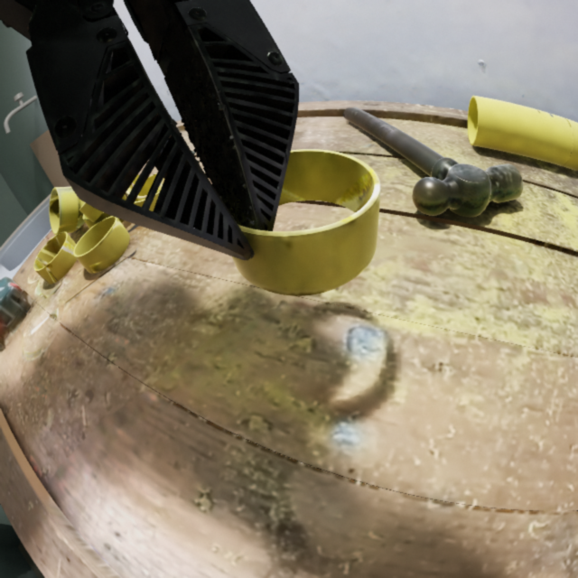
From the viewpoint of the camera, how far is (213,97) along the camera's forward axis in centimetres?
5.9

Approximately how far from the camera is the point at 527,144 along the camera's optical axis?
17.8 cm

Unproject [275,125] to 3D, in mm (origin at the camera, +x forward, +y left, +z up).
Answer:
(68, 3, 43)

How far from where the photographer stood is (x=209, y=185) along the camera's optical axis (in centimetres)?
6.1

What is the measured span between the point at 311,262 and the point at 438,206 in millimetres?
122

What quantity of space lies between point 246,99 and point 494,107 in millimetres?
252

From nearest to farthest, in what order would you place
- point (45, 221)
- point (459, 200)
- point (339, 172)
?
point (339, 172) → point (459, 200) → point (45, 221)

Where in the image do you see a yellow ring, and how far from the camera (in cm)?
[310, 257], 7.4 cm

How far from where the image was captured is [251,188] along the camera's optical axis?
6.8 centimetres

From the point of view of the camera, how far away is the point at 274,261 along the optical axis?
2.99 inches

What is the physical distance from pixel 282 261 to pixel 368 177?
0.040 m

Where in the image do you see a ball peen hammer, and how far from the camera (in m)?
(459, 189), 0.150 m

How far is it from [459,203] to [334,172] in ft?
0.344

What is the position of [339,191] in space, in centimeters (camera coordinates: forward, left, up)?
(10.6, -1.9, 3.8)

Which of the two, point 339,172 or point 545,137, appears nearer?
point 339,172

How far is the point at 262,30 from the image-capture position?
0.059 metres

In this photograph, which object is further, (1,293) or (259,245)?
(1,293)

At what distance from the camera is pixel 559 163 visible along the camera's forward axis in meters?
0.177

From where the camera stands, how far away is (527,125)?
167mm

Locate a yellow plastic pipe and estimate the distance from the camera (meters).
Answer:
(545, 136), 0.163 meters
